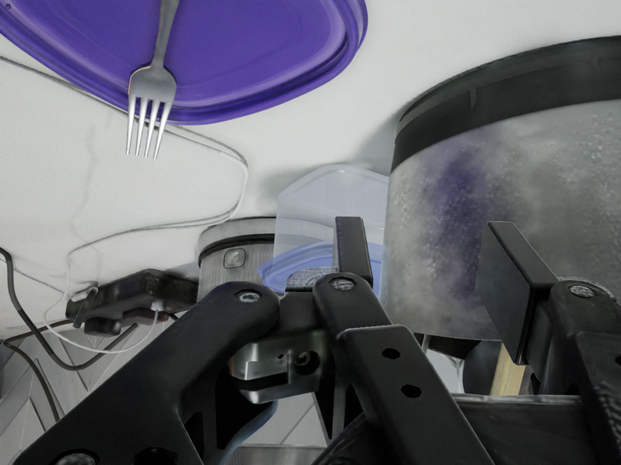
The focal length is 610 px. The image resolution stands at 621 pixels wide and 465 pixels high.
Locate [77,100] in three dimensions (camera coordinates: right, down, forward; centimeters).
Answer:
(-14.5, -8.3, 38.0)

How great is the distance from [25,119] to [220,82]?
144 millimetres

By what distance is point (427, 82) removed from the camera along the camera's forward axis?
35.8cm

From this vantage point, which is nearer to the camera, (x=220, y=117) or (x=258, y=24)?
(x=258, y=24)

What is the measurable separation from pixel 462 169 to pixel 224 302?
0.777 ft

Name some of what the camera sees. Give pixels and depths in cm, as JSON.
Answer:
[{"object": "black box", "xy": [118, 301], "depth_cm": 73.5}, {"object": "silver fork", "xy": [155, 82], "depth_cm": 35.1}, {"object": "white cord", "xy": [197, 143], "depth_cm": 41.0}]

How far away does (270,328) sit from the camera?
4.56 inches

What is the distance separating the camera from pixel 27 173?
477 mm

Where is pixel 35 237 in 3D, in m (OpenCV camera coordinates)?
(-0.276, 0.005, 0.612)

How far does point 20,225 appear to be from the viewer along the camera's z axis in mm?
584

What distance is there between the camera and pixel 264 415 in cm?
12.0

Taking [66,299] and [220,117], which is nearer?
[220,117]

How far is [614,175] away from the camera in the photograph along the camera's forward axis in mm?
286

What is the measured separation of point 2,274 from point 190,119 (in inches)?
18.90

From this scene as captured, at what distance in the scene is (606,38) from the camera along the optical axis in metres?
0.32

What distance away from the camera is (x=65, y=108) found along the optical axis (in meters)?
0.39

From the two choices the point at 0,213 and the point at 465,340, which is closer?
the point at 465,340

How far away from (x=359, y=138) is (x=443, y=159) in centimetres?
9.7
